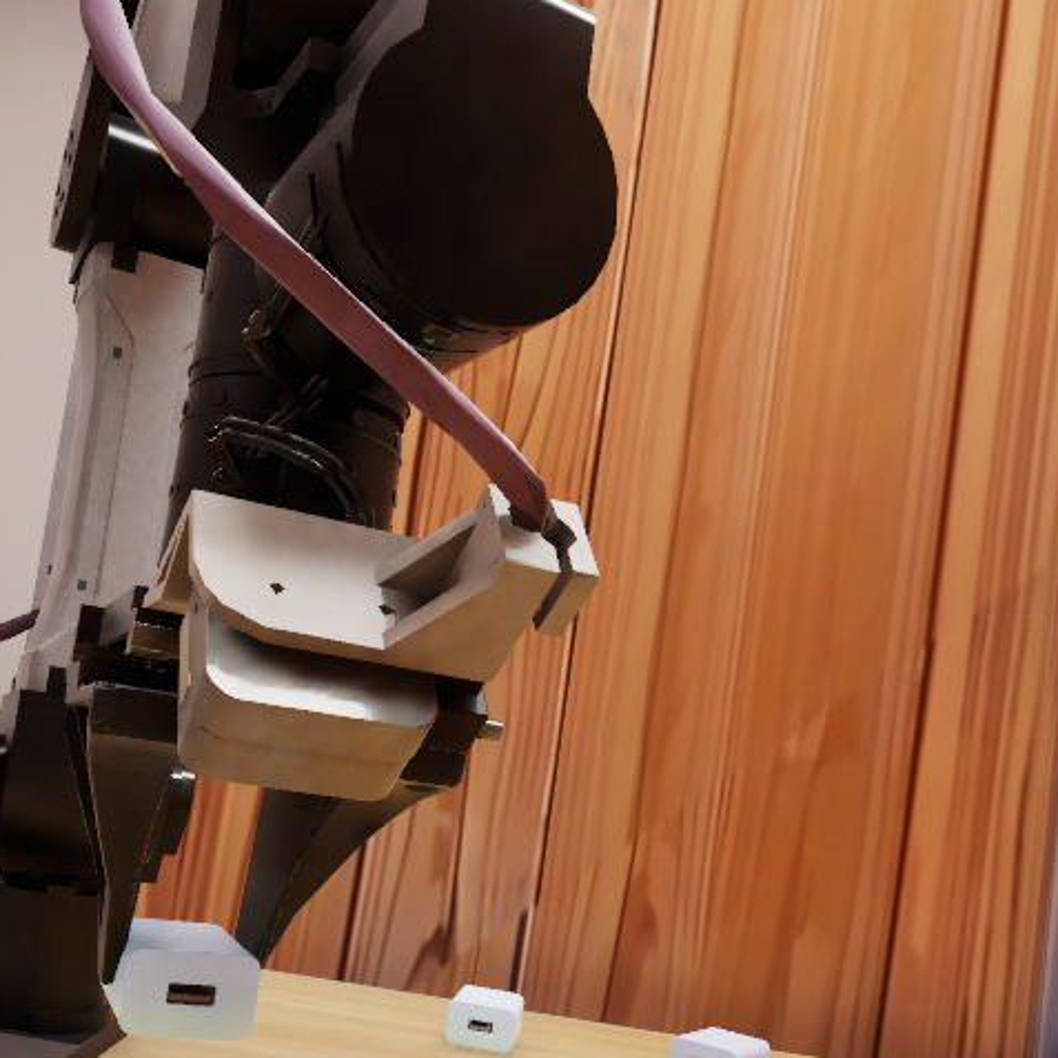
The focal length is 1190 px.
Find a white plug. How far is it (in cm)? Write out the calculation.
Location: (194, 997)
Edge pixels: (115, 974), (259, 986)
Apparent span = √((259 − 115)² + (986 − 974)²) = 144 px
True span ≈ 3.8 cm
Distance = focal length × true span ÷ apparent span = 1190 × 3.8 ÷ 144 = 31.4 cm
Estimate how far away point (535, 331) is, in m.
0.865
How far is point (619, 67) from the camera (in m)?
0.874
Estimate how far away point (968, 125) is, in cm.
85.7
